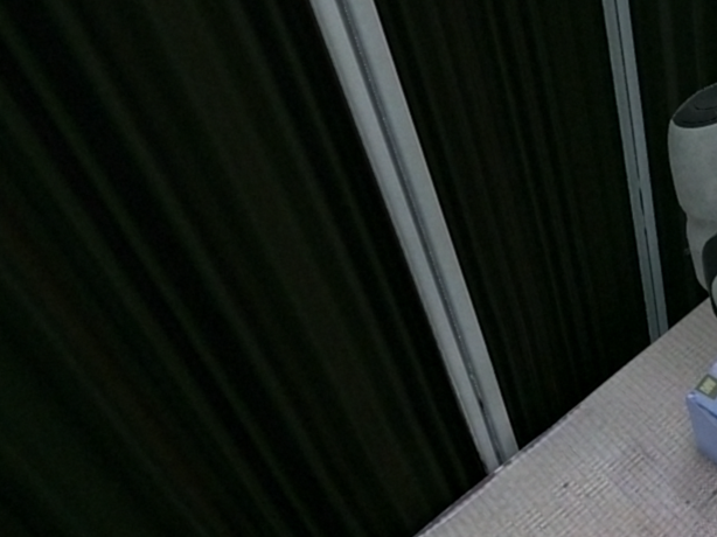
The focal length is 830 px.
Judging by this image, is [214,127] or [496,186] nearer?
[214,127]

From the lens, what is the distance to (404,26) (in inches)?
29.02

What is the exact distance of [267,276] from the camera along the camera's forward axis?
2.535 feet

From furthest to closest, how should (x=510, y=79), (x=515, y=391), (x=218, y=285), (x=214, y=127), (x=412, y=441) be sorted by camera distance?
(x=515, y=391)
(x=412, y=441)
(x=510, y=79)
(x=218, y=285)
(x=214, y=127)

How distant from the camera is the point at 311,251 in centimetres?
77.7

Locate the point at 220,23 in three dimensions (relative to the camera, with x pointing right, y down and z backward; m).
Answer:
(-0.105, -0.187, -0.649)

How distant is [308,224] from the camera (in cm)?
76.4

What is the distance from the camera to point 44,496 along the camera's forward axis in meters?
0.785

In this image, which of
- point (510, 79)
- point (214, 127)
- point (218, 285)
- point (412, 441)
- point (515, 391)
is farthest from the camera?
point (515, 391)

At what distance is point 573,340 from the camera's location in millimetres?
1132

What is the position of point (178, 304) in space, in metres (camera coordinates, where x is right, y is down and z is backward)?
(-0.155, 0.031, -0.748)

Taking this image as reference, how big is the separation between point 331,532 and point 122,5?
61.6 cm

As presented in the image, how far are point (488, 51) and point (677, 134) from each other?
0.279m

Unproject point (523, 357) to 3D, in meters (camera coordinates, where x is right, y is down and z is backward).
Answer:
(0.207, 0.112, -1.027)

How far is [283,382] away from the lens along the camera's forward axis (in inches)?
32.90

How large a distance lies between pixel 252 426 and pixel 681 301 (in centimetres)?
81.7

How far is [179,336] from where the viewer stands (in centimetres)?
76.3

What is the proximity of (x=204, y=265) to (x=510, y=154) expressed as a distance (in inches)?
14.46

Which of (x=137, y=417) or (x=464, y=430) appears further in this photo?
(x=464, y=430)

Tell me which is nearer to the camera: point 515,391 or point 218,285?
point 218,285

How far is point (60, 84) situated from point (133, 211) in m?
0.115

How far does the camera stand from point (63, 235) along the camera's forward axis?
2.227 feet

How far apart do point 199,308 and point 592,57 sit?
587 mm
